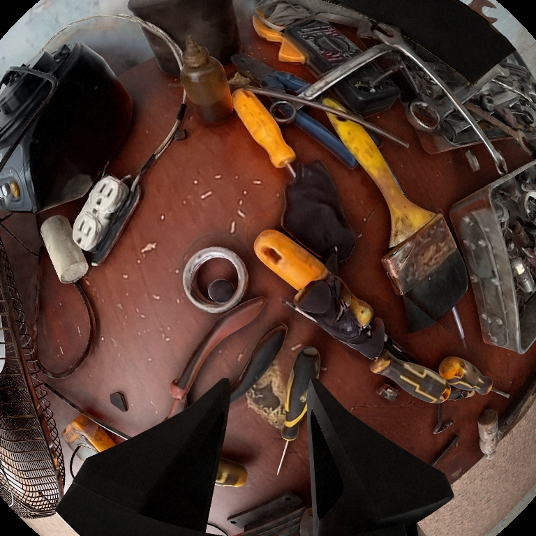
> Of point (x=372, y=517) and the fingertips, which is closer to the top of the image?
The fingertips are closer to the top edge than point (x=372, y=517).
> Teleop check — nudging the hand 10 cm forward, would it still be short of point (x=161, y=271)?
no
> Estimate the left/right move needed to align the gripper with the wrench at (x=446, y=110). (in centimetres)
The lateral move that lines the hand up with the wrench at (x=446, y=110) is 15.0 cm right.
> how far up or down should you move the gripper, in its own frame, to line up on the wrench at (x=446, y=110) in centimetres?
The up/down offset of the wrench at (x=446, y=110) from the tool axis, in the gripper's frame, is 17.4 cm up.
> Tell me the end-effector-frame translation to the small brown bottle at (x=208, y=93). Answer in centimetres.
The TCP reaches the small brown bottle at (x=208, y=93) after a tool-frame translation of 5.0 cm left, 16.7 cm up and 9.4 cm forward.
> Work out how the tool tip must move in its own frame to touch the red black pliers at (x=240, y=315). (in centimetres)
To touch the red black pliers at (x=240, y=315), the robot must shift its gripper 2.3 cm left, 0.4 cm up and 6.4 cm forward.
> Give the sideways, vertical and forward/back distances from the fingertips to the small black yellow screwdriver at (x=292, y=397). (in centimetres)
For the tool tip to get to the small black yellow screwdriver at (x=292, y=397), move it 1.5 cm right, 5.1 cm down and 4.0 cm forward.
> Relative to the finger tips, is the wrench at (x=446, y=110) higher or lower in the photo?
The wrench at (x=446, y=110) is higher in the photo.
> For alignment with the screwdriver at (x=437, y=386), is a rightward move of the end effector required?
yes
